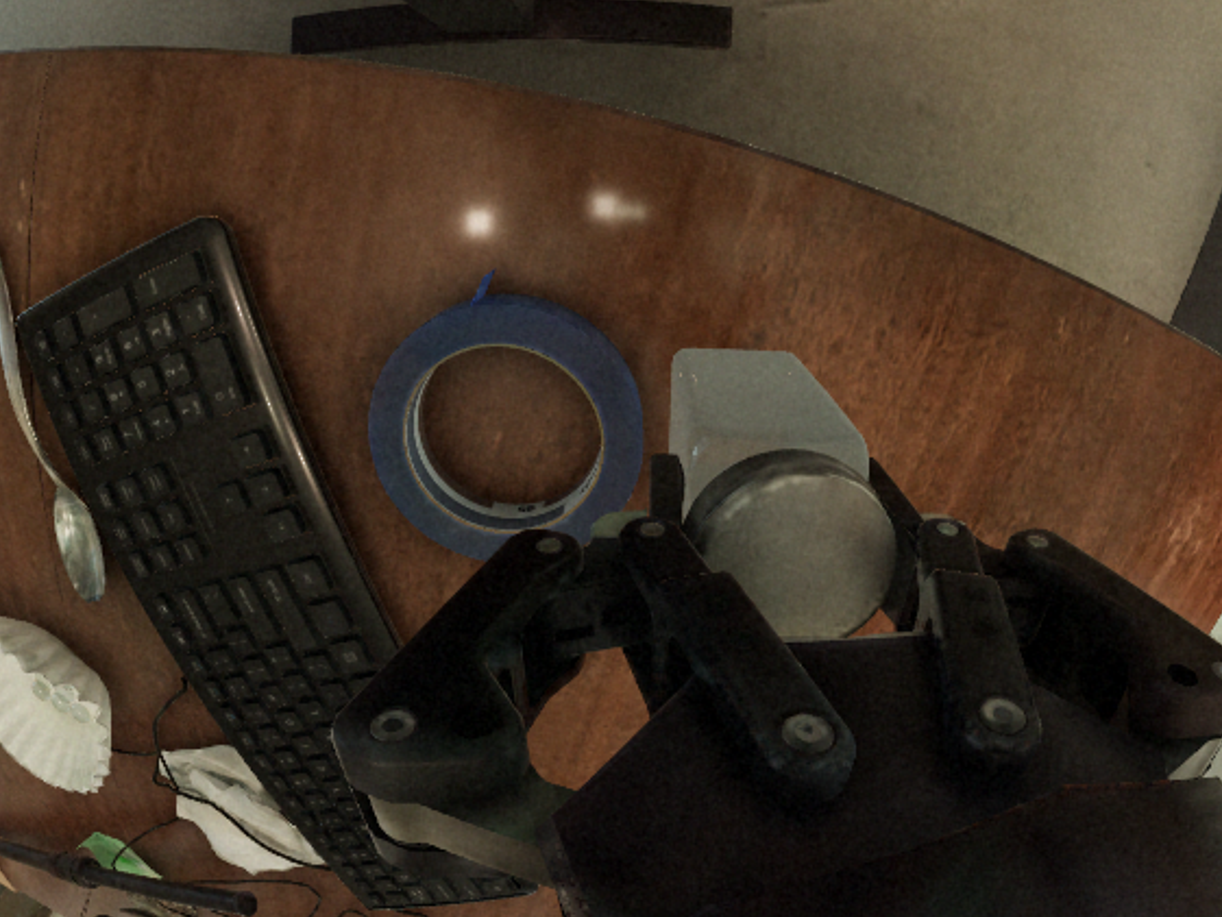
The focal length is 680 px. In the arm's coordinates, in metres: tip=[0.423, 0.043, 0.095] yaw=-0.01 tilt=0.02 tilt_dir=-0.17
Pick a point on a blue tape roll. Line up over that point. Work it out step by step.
Blue tape roll: pixel (406, 380)
Spot straight below the gripper: (726, 407)
Offset right in the picture ~ -0.118 m
Offset up in the picture ~ 0.002 m
Picture right, in the arm's axes = (cos(yaw), sin(yaw)) = (cos(-0.01), sin(-0.01)) = (1.000, -0.010)
Picture up, in the arm's axes = (-sin(yaw), cos(yaw)) = (0.010, 1.000)
Move = offset right * picture right + offset up * picture up = -0.118 * (1.000, -0.010) + 0.002 * (0.010, 1.000) = (-0.118, 0.003) m
Target = tip + move = (0.423, 0.043) + (-0.118, 0.003) = (0.305, 0.046) m
Length of the move = sqrt((-0.118)**2 + 0.003**2) = 0.118 m
Lined up before moving (within 0.02 m)? 0.118 >= 0.02, so no
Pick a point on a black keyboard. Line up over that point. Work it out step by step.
Black keyboard: pixel (208, 471)
Spot straight below the gripper: (726, 407)
Offset right in the picture ~ -0.228 m
Offset up in the picture ~ -0.042 m
Picture right, in the arm's axes = (cos(yaw), sin(yaw)) = (cos(-0.01), sin(-0.01)) = (1.000, -0.010)
Picture up, in the arm's axes = (-sin(yaw), cos(yaw)) = (0.010, 1.000)
Move = offset right * picture right + offset up * picture up = -0.228 * (1.000, -0.010) + (-0.042) * (0.010, 1.000) = (-0.228, -0.040) m
Target = tip + move = (0.423, 0.043) + (-0.228, -0.040) = (0.195, 0.003) m
Length of the move = sqrt((-0.228)**2 + (-0.040)**2) = 0.231 m
Lined up before moving (within 0.02 m)? 0.231 >= 0.02, so no
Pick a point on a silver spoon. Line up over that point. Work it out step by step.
Silver spoon: pixel (68, 528)
Spot straight below the gripper: (726, 407)
Offset right in the picture ~ -0.355 m
Offset up in the picture ~ -0.087 m
Picture right, in the arm's axes = (cos(yaw), sin(yaw)) = (cos(-0.01), sin(-0.01)) = (1.000, -0.010)
Picture up, in the arm's axes = (-sin(yaw), cos(yaw)) = (0.010, 1.000)
Move = offset right * picture right + offset up * picture up = -0.355 * (1.000, -0.010) + (-0.087) * (0.010, 1.000) = (-0.356, -0.083) m
Target = tip + move = (0.423, 0.043) + (-0.356, -0.083) = (0.067, -0.040) m
Length of the move = sqrt((-0.356)**2 + (-0.083)**2) = 0.366 m
Lined up before moving (within 0.02 m)? 0.366 >= 0.02, so no
